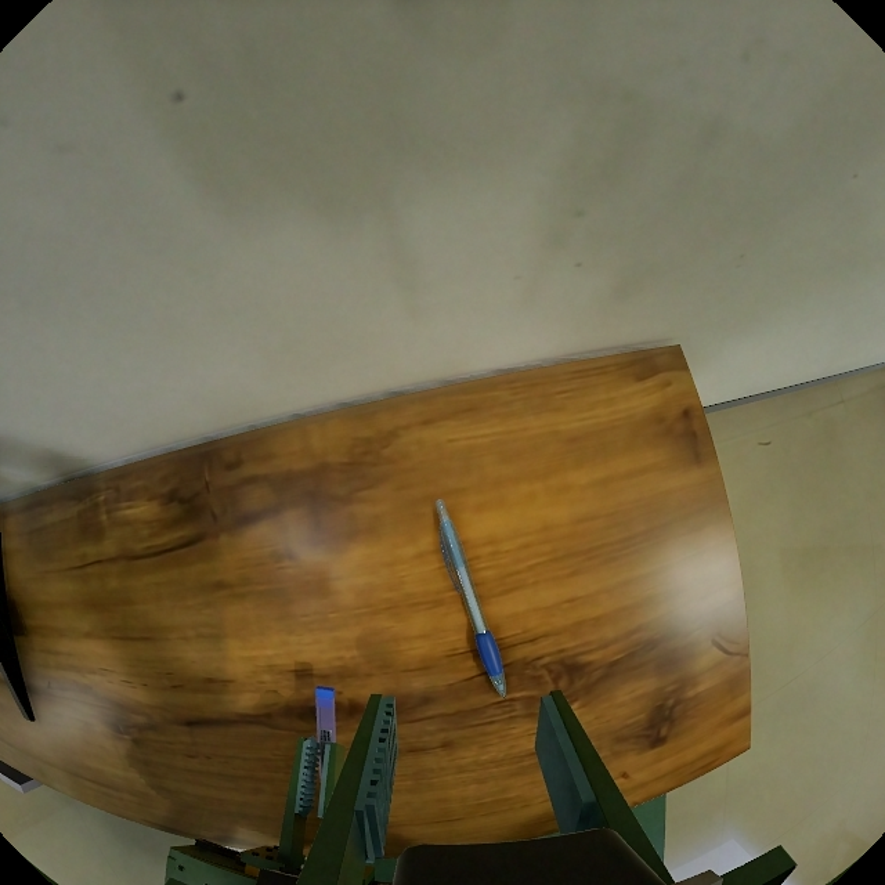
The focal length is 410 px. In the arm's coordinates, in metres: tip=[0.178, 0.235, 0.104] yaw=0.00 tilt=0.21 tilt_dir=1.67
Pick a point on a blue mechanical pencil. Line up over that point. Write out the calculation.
Blue mechanical pencil: at (452, 542)
Going straight down, the gripper lands at: (458, 629)
Gap right in the picture ≈ -0.004 m
Gap up in the picture ≈ 0.055 m
Picture right, in the arm's axes = (cos(yaw), sin(yaw)) = (cos(0.00), sin(0.00)) = (1.000, 0.000)
Picture up, in the arm's axes = (-sin(yaw), cos(yaw)) = (0.000, 1.000)
Move = gap right × picture right + gap up × picture up = -0.004 × (1.000, 0.000) + 0.055 × (0.000, 1.000) = (-0.004, 0.055) m
New position = tip + move = (0.178, 0.235) + (-0.004, 0.055) = (0.174, 0.290) m
Distance to move = √((-0.004)² + 0.055²) = 0.055 m
Lined up before the move (within 0.02 m)? 0.055 ≥ 0.02, so no
